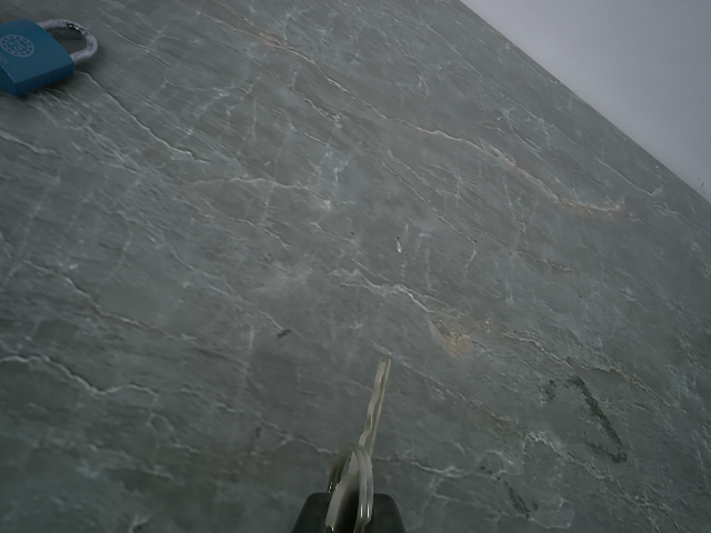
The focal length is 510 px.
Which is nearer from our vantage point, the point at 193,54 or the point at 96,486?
the point at 96,486

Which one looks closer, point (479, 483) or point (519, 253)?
point (479, 483)

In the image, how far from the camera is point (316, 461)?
0.165 metres

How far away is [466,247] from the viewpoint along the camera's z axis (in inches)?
10.08

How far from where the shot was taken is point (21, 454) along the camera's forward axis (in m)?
0.130

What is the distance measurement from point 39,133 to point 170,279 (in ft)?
0.229

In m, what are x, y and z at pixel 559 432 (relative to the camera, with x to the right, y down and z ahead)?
(0.088, 0.072, 0.221)

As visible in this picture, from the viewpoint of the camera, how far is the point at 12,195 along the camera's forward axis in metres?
0.163

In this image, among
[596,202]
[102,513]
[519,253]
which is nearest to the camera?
[102,513]

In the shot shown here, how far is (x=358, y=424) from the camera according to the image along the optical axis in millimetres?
178

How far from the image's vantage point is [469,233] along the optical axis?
263mm

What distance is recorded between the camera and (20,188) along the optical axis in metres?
0.166

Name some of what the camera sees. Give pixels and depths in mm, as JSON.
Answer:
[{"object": "metal key", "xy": [348, 494], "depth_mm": 87}, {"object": "small blue padlock", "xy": [42, 58], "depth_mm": 182}]

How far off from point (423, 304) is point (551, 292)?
8.8cm

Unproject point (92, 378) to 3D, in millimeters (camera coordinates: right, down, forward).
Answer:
(-76, 32, 147)

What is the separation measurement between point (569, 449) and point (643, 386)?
0.076m

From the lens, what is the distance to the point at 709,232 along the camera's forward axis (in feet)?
1.341
